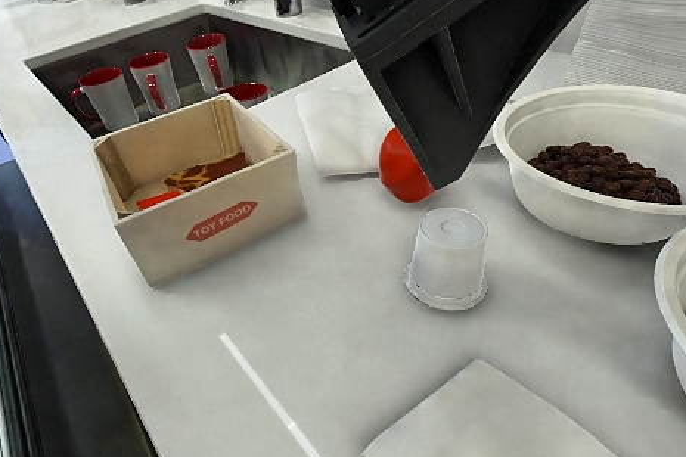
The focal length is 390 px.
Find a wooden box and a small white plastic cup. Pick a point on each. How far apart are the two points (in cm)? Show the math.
Wooden box: pixel (179, 136), depth ~ 36.3 cm
Small white plastic cup: pixel (462, 276), depth ~ 22.1 cm
Offset across the image ~ 23.1 cm
Depth offset = 36.3 - 22.1 = 14.2 cm
Total distance = sqrt(offset across the image**2 + depth offset**2) = sqrt(23.1**2 + 14.2**2) = 27.1 cm
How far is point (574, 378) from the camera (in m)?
0.201
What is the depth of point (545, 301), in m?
0.235
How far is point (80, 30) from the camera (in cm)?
88.1
